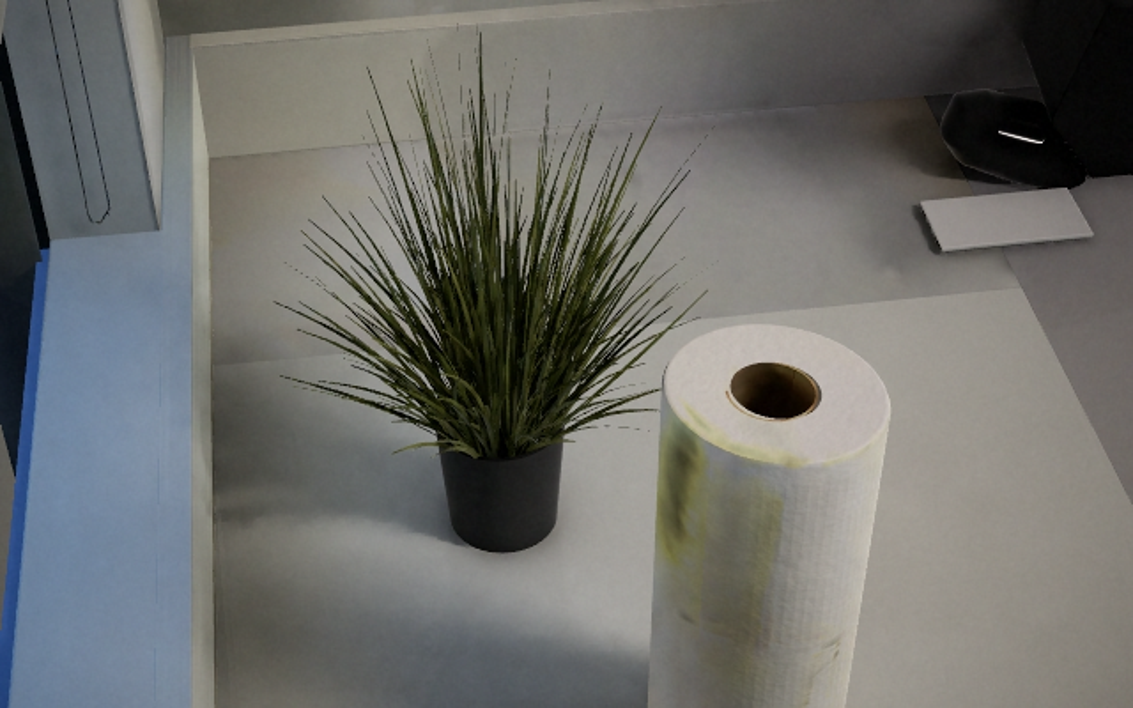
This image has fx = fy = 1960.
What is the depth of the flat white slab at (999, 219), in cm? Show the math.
Real size ≈ 11.6 cm
Opposite edges: (929, 227), (1080, 212)
Size in the image = √((1080 − 929)² + (227 − 212)²) = 152 px
Distance from the camera = focal length × real size ÷ size in the image = 1960 × 11.6 ÷ 152 = 149.6 cm
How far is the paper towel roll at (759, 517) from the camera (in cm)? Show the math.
Real size ≈ 10.5 cm
Opposite edges: (656, 513), (872, 523)
Size in the image = √((872 − 656)² + (523 − 513)²) = 216 px
Distance from the camera = focal length × real size ÷ size in the image = 1960 × 10.5 ÷ 216 = 95.3 cm
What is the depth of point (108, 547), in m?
1.084
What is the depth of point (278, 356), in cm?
136.2
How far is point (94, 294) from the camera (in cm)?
125.2
